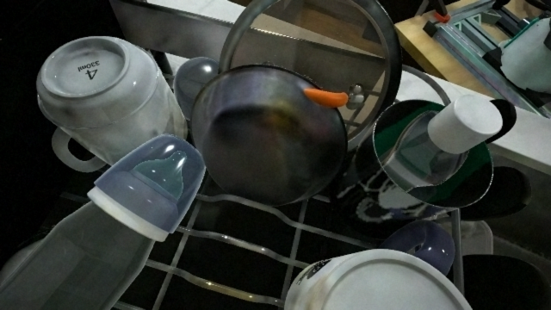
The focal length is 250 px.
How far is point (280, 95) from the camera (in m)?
0.167
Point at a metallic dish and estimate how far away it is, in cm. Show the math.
Location: (263, 144)
Edge pixels: (233, 68), (305, 199)
Apparent size = sqrt((305 - 233)**2 + (199 - 68)**2) = 149 px
Actual size ~ 11.2 cm
Depth = focal length * actual size / apparent size = 250 * 11.2 / 149 = 18.8 cm
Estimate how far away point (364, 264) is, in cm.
12.1
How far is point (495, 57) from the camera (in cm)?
60.2
